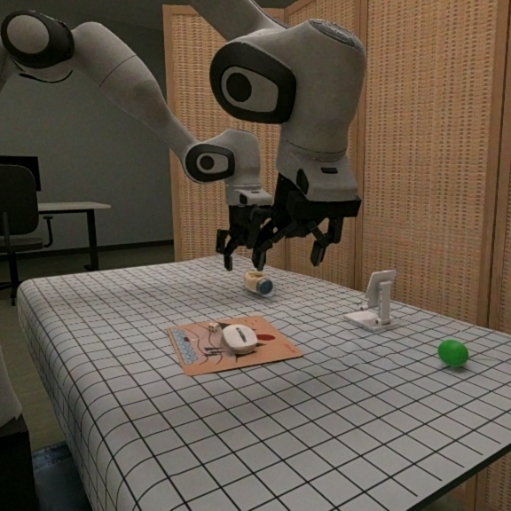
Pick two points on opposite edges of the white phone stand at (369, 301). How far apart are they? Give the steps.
Physical size ≈ 10.8 cm
Endpoints: (369, 278), (369, 330)
Size in pixels = 330 - 278 = 52 px
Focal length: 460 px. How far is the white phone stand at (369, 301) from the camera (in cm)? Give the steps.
Depth = focal length × physical size / size in pixels = 460 × 10.8 / 52 = 95.5 cm
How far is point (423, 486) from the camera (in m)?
0.477
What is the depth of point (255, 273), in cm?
130.7
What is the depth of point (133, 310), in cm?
108.2
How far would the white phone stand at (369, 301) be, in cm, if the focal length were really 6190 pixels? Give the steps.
Depth = focal length × physical size / size in pixels = 6190 × 10.8 / 52 = 1285.6 cm
